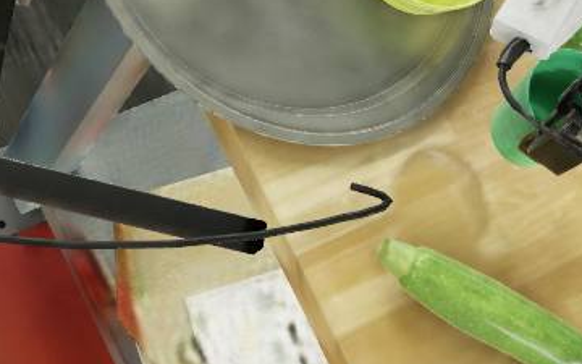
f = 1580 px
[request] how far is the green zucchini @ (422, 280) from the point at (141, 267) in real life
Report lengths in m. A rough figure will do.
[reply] 0.5 m
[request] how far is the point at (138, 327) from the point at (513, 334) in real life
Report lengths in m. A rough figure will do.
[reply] 0.6 m
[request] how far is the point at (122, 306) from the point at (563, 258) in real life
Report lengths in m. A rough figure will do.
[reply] 0.5 m
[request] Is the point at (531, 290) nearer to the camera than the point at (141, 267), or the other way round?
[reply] The point at (531, 290)
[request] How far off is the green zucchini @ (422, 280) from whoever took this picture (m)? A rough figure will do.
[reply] 1.1 m
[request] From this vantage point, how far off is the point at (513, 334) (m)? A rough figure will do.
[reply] 1.1 m
